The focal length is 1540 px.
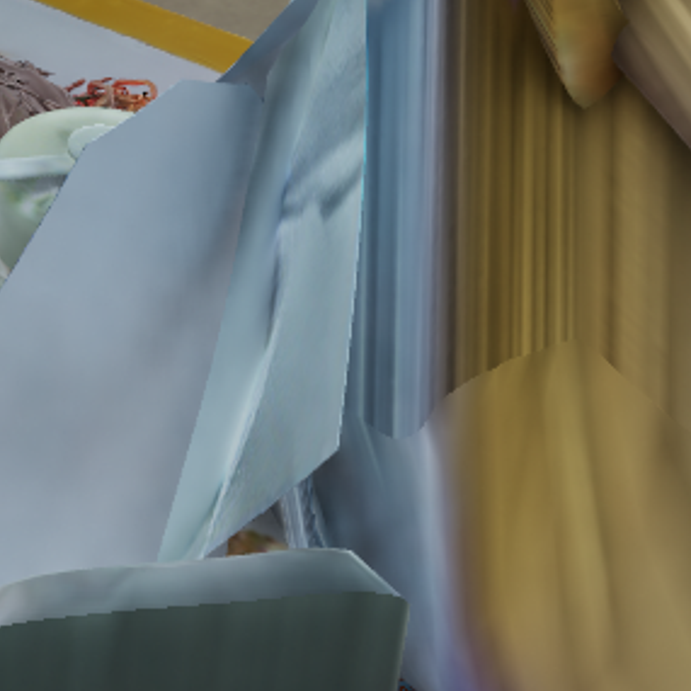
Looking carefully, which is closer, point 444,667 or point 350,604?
point 350,604

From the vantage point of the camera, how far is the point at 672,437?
0.463 metres

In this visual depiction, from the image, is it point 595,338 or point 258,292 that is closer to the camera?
point 258,292

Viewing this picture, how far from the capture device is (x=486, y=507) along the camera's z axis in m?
0.477

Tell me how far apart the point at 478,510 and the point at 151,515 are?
0.327ft

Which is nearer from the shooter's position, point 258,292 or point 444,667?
point 258,292

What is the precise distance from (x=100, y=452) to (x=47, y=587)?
6.64 inches

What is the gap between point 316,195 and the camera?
37.5 centimetres

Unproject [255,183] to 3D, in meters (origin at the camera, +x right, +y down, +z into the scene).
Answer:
(-0.026, -0.048, 0.454)

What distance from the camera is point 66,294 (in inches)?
16.25

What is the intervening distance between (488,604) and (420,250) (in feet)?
0.392

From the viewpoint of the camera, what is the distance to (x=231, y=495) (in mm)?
335

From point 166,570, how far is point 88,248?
0.152m

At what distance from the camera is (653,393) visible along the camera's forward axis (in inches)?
18.26

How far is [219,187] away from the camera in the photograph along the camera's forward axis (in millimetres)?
447

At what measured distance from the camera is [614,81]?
445 millimetres

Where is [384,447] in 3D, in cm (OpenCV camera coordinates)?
(1.2, 3.1, 47.7)

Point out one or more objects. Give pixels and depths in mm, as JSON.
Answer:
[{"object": "folded paper", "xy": [284, 347], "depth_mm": 349}]
